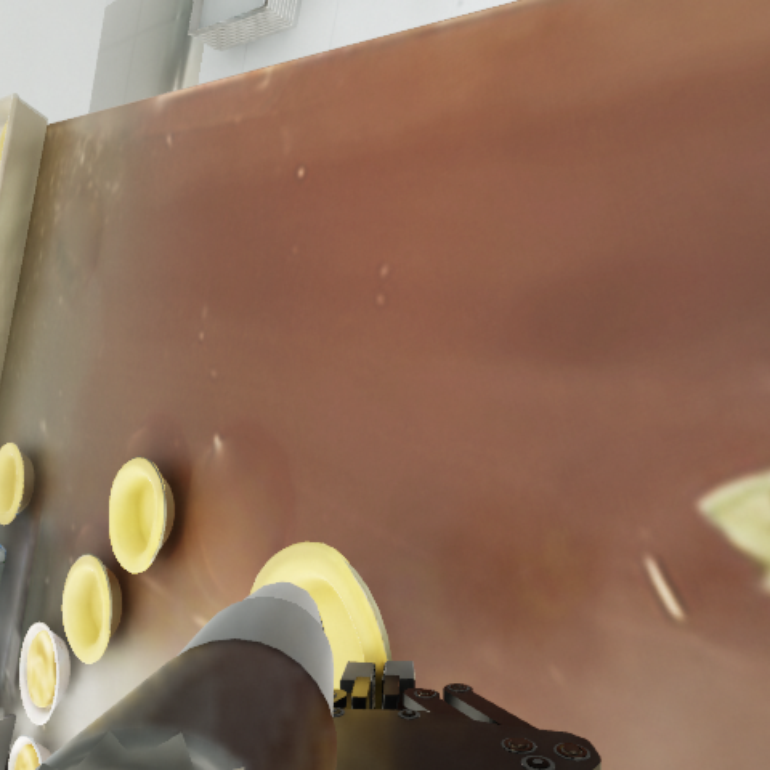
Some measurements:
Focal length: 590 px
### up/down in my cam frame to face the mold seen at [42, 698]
The gripper, to aim squarely at the mold seen at [42, 698], must move in the image down.

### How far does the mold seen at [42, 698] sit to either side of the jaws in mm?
The horizontal offset in the image from the tool tip to the mold seen at [42, 698] is 276 millimeters left.

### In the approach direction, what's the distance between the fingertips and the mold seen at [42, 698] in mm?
The mold seen at [42, 698] lies ahead of the gripper tips, along the gripper axis, by 293 millimeters.

